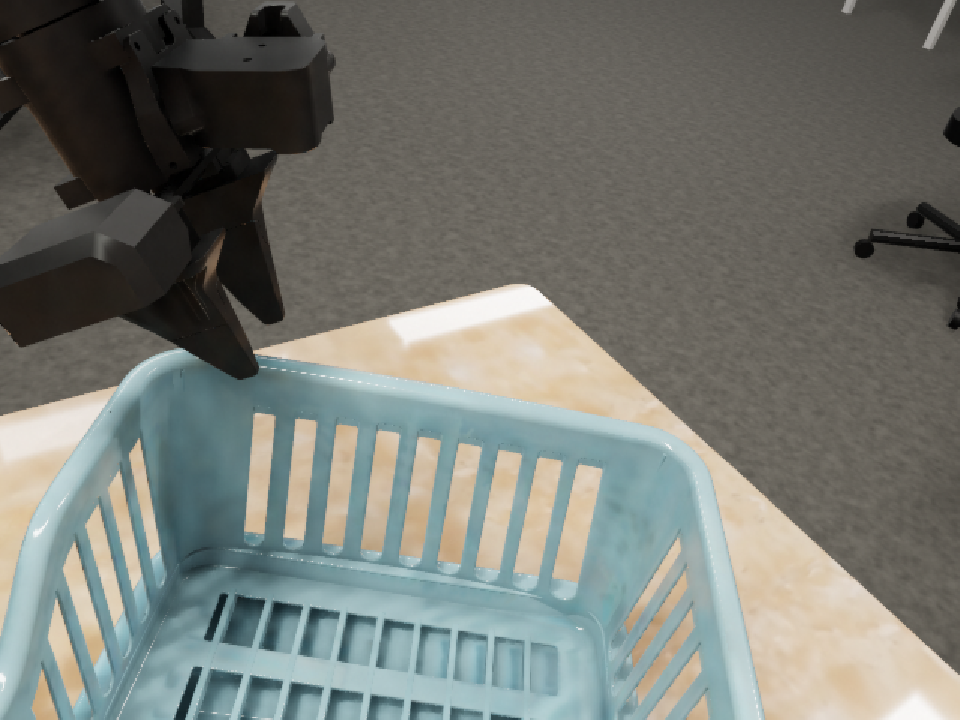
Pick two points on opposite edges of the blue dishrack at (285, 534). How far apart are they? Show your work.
Physical size ≈ 27.9 cm
Opposite edges: (25, 534), (724, 534)
Size in the image = 724 - 25 = 699 px
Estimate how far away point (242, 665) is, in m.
0.426
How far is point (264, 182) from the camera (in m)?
0.382
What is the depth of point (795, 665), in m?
0.541
